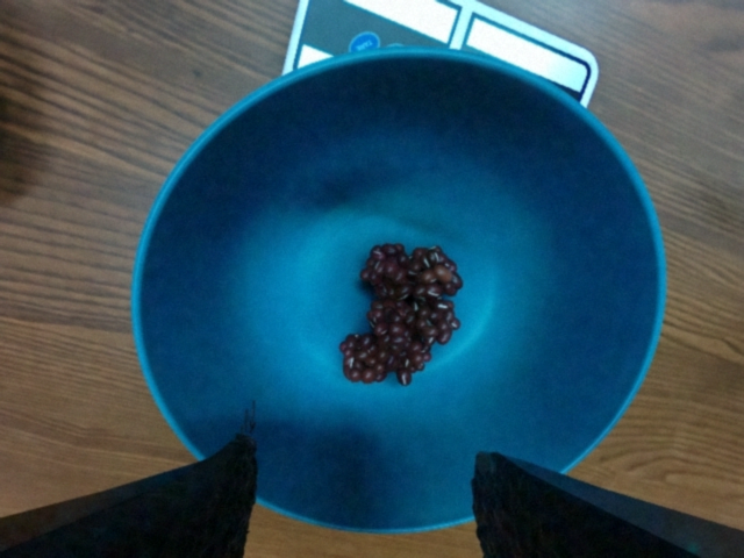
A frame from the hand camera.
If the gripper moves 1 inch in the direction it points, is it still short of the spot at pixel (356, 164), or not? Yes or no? yes
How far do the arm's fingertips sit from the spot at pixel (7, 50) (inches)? approximately 10.4 inches
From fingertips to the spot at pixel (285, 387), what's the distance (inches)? approximately 3.5 inches
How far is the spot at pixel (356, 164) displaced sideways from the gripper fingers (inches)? left: 0.2 inches
